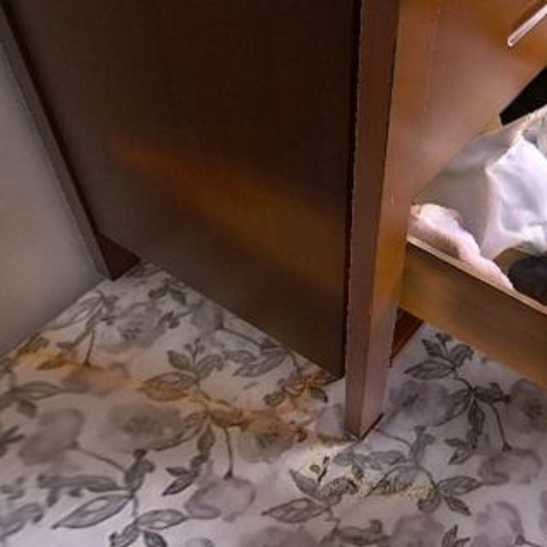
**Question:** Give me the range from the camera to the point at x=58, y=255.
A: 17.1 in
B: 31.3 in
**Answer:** B

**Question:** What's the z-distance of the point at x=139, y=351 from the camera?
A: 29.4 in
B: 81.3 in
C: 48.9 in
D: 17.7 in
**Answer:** A

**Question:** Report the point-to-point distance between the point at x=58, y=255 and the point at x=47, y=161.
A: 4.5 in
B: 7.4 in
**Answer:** A

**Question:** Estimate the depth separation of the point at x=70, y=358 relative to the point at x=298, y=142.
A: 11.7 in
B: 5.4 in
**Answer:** A

